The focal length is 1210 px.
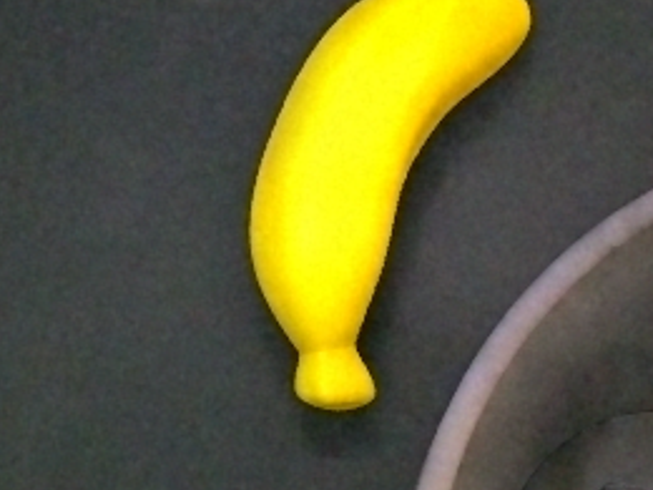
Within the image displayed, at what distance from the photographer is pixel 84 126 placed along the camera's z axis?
0.264 meters

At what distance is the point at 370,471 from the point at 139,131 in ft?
0.289

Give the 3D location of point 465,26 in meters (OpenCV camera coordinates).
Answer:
(0.028, -0.044, 0.241)

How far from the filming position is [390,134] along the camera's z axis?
0.232 metres

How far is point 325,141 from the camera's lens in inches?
9.01

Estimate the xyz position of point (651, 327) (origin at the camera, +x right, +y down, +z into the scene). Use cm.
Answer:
(6.1, 1.5, 22.2)

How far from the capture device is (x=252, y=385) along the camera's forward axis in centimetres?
25.2

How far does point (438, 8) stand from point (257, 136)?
5.0 cm

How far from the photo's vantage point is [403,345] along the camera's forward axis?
25.4 centimetres

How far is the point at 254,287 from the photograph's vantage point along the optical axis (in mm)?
256

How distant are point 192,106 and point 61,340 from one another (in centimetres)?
5.8

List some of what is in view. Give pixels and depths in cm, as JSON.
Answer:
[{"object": "yellow banana", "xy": [337, 114], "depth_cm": 23.0}]

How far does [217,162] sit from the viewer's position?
0.262m

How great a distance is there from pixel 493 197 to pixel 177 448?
0.282 ft

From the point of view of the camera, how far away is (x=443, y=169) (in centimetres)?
26.2
